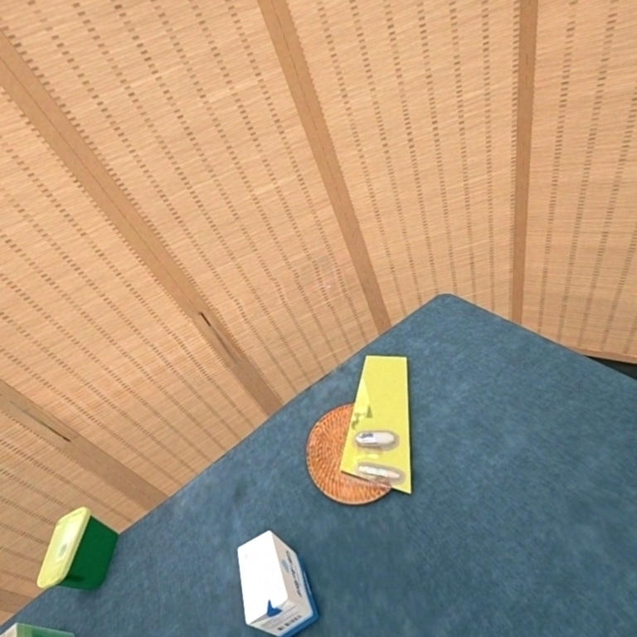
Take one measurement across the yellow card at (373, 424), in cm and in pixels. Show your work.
Actual size ≈ 9.1 cm
Edges: (350, 424), (408, 424)
Apparent size = 408 − 350 = 58 px
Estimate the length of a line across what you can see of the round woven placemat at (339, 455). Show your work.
Actual size ≈ 14.8 cm
Edges: (322, 417), (361, 504)
Apparent size = √((361 − 322)² + (504 − 417)²) = 95 px
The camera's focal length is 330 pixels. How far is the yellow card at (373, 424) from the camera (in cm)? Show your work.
Depth = focal length × actual size / apparent size = 330 × 9.1 / 58 = 51.8 cm
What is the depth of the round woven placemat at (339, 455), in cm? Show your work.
Depth = focal length × actual size / apparent size = 330 × 14.8 / 95 = 51.4 cm
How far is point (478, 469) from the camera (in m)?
0.442
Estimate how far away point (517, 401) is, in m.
0.494
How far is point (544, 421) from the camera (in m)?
0.463
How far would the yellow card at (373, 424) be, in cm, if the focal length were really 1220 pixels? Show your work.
Depth = focal length × actual size / apparent size = 1220 × 9.1 / 58 = 191.4 cm
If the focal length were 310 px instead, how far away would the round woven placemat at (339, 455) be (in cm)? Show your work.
Depth = focal length × actual size / apparent size = 310 × 14.8 / 95 = 48.3 cm
